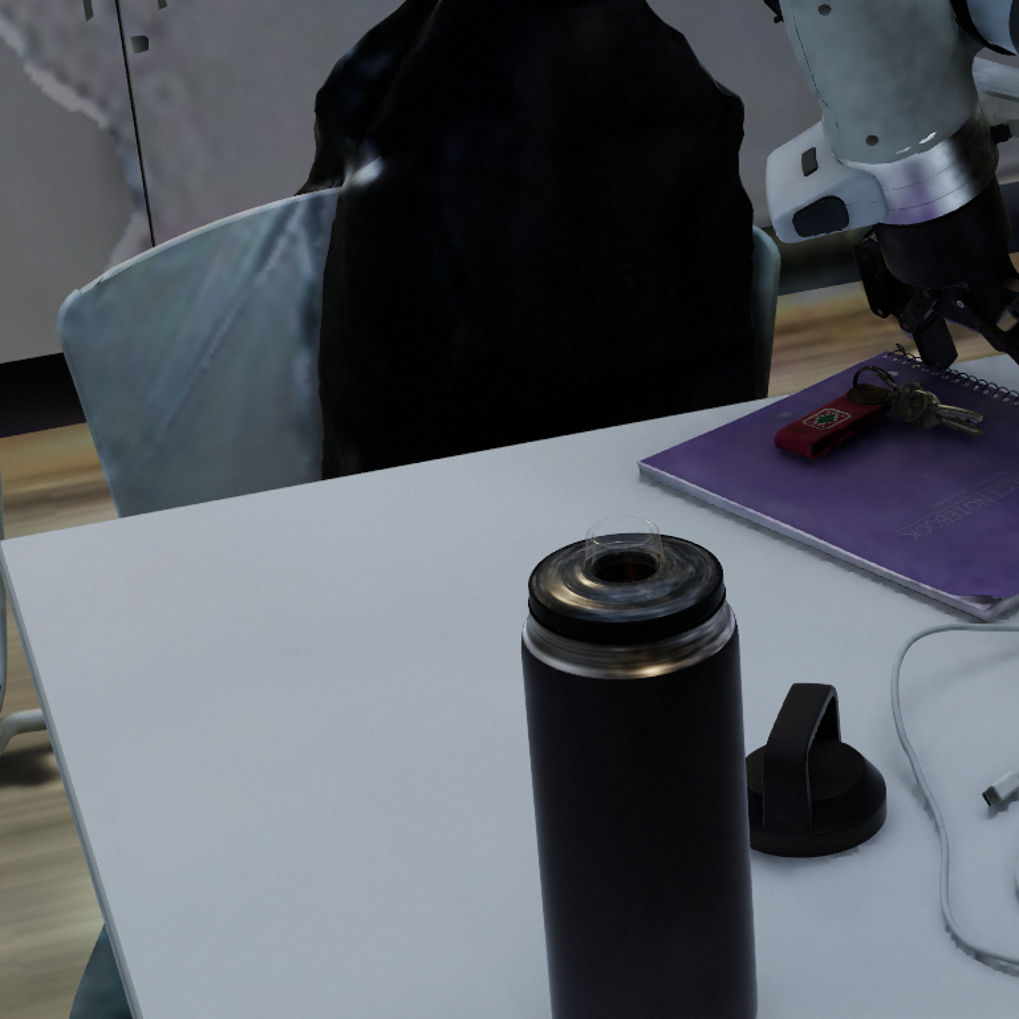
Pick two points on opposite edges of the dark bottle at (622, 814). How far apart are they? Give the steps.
True span ≈ 8.5 cm
Edge pixels: (534, 819), (748, 808)
Span in pixels = √((748 - 534)² + (819 - 808)²) = 214 px
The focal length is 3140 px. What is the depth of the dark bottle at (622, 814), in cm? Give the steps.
Distance = focal length · true span / span in pixels = 3140 · 8.5 / 214 = 124.7 cm
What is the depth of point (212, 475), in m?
2.069
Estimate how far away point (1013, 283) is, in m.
1.775
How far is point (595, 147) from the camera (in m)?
1.969
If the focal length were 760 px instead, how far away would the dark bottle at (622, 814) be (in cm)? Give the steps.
Distance = focal length · true span / span in pixels = 760 · 8.5 / 214 = 30.2 cm
